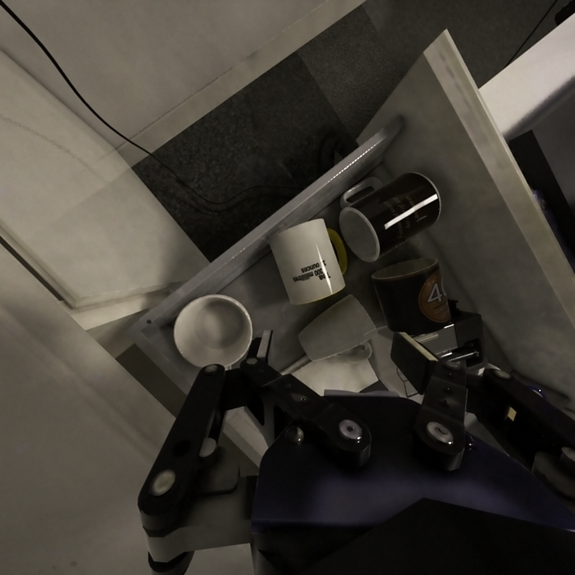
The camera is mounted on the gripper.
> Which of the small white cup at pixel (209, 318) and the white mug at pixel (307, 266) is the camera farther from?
Probably the small white cup.
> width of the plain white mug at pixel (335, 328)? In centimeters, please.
Approximately 10.3 cm.
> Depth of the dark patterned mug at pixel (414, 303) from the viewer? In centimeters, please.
The dark patterned mug at pixel (414, 303) sits about 28.3 cm away.
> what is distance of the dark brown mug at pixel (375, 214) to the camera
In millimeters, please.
Around 263 mm.
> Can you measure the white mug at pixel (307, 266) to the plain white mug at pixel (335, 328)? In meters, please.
About 0.098 m.
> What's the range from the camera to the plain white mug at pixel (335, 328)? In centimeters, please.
Its depth is about 29.1 cm.
